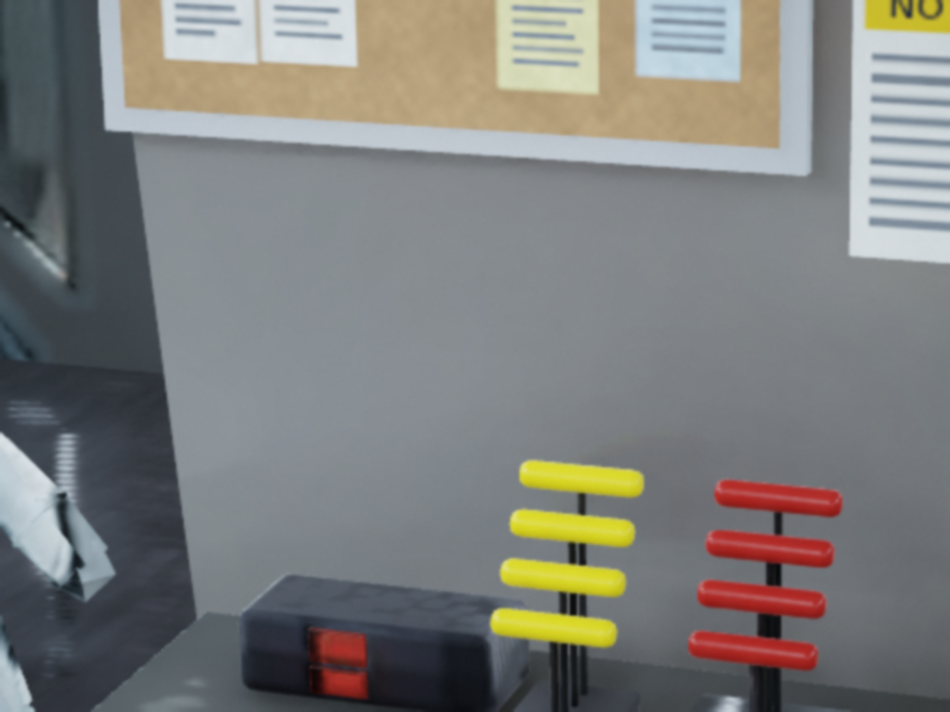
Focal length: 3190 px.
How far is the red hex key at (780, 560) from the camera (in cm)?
227.5
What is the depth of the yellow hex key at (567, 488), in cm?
239.2
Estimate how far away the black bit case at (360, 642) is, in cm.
244.5
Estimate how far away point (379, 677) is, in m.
2.421
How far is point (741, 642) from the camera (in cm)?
224.1
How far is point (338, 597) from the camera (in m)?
2.470
